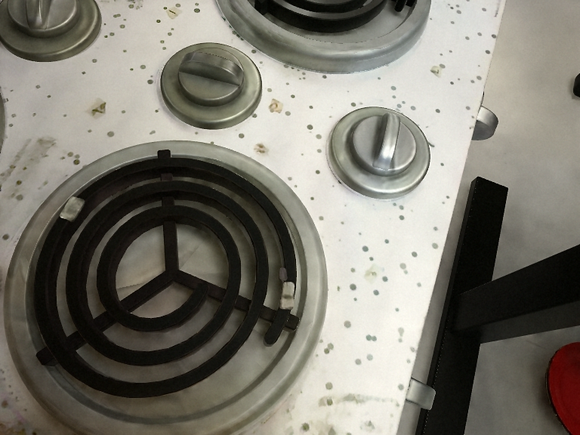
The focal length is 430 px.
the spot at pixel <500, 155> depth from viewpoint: 0.936 meters
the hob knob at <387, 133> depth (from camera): 0.206 meters
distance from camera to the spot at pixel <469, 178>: 0.905 meters
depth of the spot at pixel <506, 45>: 1.063 meters
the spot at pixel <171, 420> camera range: 0.161 meters
